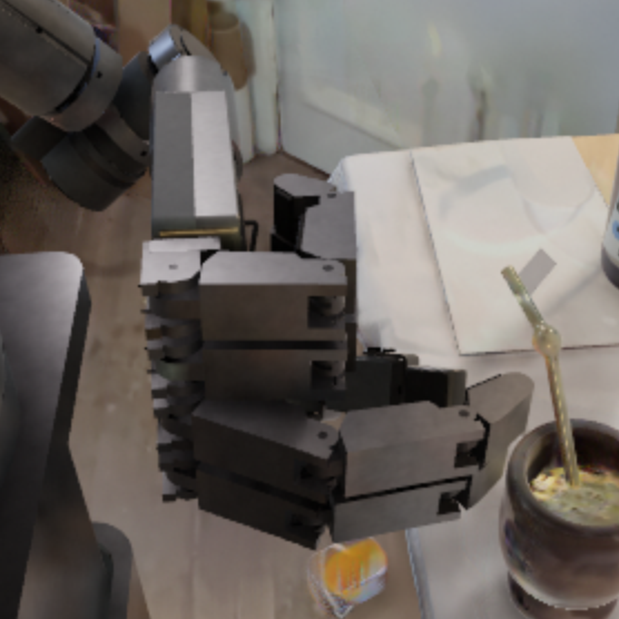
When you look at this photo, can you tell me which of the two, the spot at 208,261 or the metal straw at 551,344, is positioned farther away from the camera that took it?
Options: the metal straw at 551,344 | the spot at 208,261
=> the metal straw at 551,344
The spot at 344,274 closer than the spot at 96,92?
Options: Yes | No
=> Yes
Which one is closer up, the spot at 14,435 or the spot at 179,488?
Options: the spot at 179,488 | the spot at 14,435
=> the spot at 14,435
